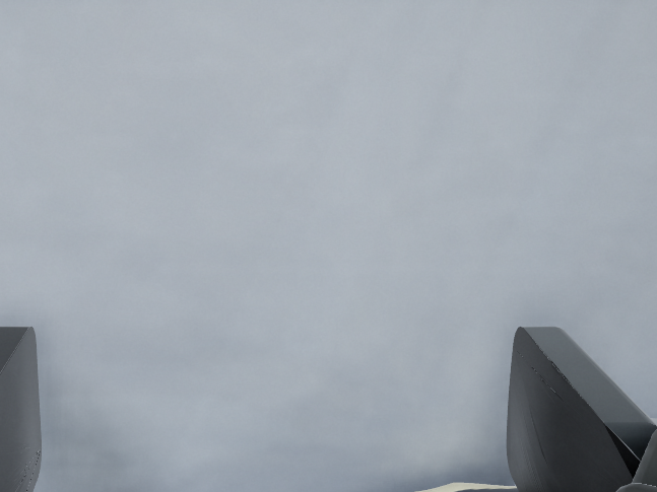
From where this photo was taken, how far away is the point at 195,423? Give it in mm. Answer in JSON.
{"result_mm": 170}
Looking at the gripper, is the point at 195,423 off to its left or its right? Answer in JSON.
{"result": "left"}
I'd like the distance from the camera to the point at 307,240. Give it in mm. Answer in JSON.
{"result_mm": 150}
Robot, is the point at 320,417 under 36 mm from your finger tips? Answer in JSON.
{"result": true}
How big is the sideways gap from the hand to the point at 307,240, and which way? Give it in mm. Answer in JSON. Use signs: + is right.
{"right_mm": 5}
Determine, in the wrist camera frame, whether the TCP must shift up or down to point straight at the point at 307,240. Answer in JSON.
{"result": "up"}
